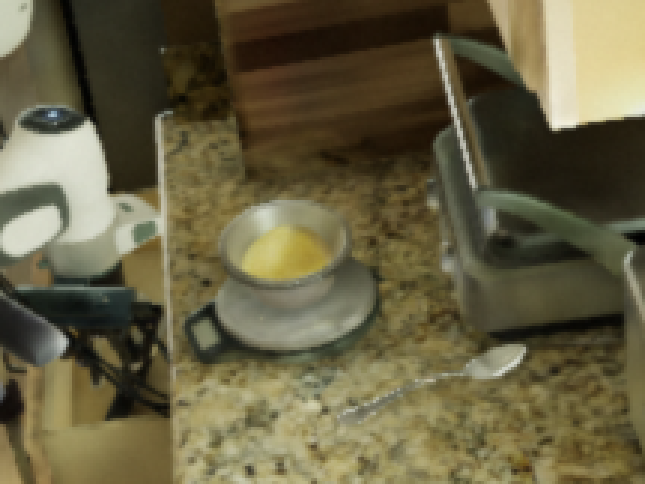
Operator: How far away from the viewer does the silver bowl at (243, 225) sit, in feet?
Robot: 6.5 feet
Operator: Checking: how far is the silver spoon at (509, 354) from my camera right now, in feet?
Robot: 6.2 feet
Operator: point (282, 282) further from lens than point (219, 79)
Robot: No
